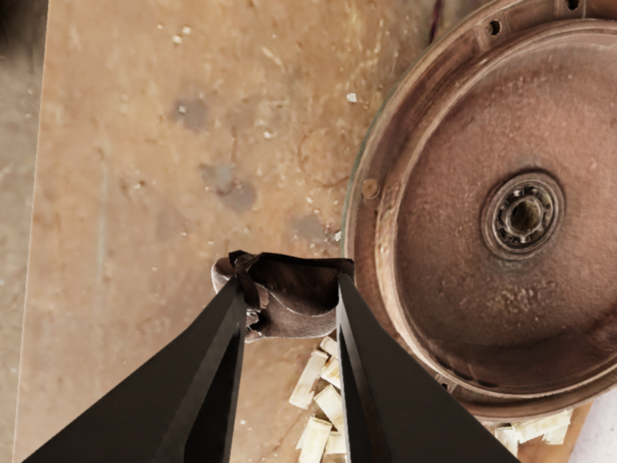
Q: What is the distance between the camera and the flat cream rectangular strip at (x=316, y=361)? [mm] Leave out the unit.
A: 226
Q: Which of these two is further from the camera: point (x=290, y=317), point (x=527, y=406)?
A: point (x=527, y=406)
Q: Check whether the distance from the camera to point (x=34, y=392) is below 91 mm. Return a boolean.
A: False
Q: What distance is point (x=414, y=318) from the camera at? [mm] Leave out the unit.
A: 200
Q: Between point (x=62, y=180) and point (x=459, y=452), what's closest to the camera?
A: point (x=459, y=452)
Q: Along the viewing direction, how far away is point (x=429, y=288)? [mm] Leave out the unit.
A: 205
